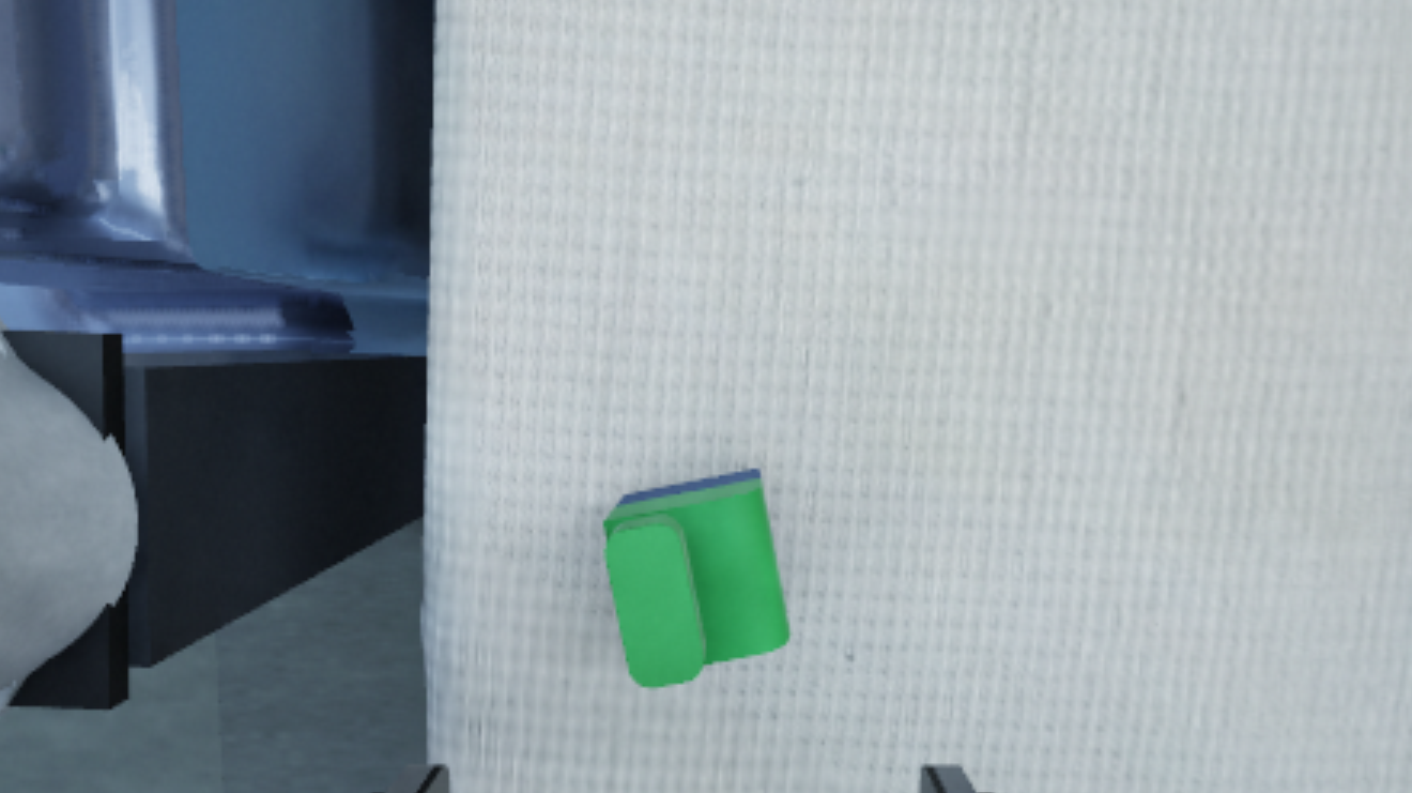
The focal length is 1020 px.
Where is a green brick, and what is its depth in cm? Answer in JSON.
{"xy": [704, 601], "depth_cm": 39.1}
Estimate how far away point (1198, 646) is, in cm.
46.8
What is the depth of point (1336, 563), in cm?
46.3
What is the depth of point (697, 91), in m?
0.45
